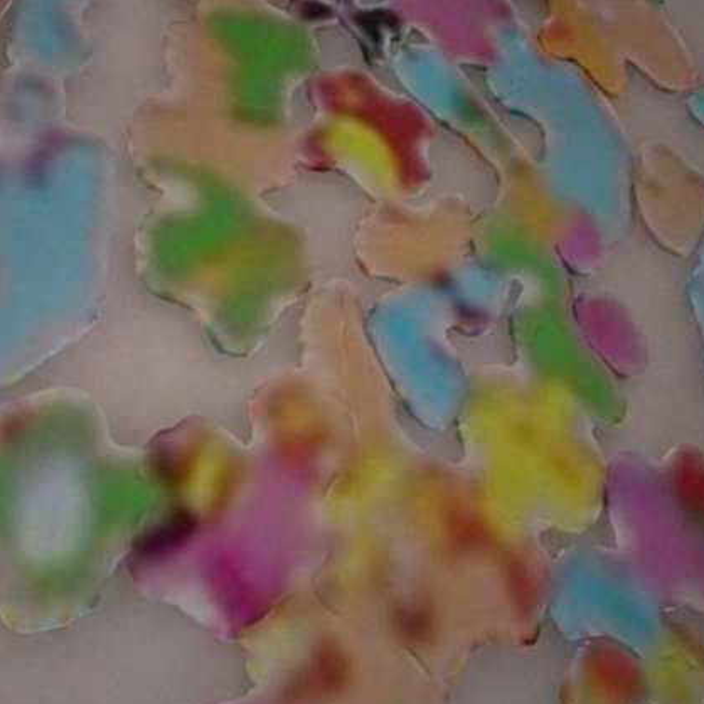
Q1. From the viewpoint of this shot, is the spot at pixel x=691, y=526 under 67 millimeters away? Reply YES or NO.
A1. NO

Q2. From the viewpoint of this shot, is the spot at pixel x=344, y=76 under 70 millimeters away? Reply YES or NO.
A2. NO

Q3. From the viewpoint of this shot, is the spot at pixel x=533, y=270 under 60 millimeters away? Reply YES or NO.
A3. NO

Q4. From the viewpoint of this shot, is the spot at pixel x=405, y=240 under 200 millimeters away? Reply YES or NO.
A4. YES

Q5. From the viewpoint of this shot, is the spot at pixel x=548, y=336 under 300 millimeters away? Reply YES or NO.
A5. YES

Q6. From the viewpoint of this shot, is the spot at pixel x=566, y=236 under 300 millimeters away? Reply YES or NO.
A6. YES

